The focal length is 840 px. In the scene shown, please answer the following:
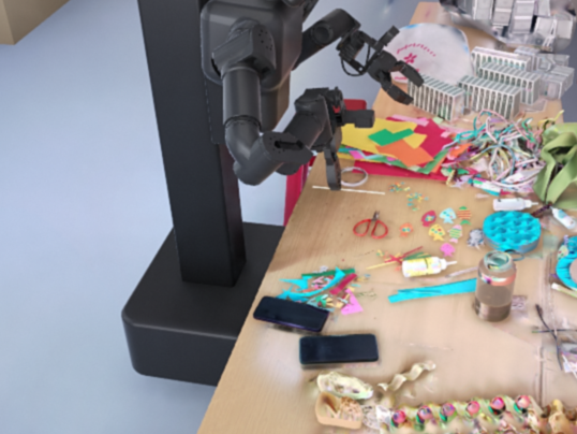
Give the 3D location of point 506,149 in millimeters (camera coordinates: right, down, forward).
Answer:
(617, -189, 2371)

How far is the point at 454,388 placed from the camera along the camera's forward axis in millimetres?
1698

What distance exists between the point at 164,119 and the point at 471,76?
0.983 m

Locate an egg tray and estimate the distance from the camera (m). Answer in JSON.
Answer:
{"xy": [425, 427], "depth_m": 1.603}

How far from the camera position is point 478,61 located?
9.150 feet

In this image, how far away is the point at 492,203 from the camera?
2220 millimetres

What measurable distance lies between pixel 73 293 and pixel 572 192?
6.068ft

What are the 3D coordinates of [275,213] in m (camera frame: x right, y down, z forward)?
(-0.056, -0.016, 3.529)

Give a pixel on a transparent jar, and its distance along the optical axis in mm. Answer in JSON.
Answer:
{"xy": [496, 298], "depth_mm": 1803}

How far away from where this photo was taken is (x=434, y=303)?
1910 millimetres

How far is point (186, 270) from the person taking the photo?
2665mm

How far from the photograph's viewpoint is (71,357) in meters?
2.886

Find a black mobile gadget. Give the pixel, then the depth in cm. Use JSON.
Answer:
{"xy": [270, 306], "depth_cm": 191.3}

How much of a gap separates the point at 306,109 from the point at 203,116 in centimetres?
42.7

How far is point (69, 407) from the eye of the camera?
269.8 cm

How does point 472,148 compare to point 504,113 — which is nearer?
point 472,148

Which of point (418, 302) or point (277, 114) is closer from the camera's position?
point (418, 302)

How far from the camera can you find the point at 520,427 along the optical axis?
1.606m

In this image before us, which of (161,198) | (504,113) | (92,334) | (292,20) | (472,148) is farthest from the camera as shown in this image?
(161,198)

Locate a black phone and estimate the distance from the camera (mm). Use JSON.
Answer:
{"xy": [355, 349], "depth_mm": 1788}

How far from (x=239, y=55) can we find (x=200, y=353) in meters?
1.004
